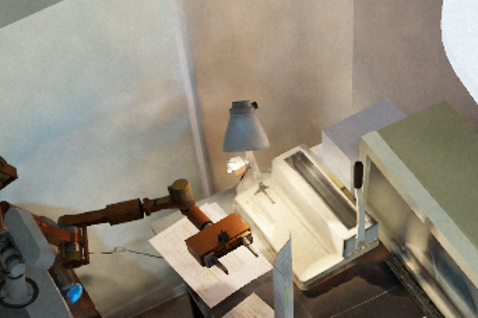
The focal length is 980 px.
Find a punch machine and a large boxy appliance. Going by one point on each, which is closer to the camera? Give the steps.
Punch machine: at (290, 197), depth ≈ 278.6 cm
Large boxy appliance: at (428, 201), depth ≈ 241.6 cm
Compare the depths: 241.6 < 278.6
Closer: large boxy appliance
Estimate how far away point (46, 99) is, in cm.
276.0
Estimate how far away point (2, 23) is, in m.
2.508
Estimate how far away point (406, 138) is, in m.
2.550
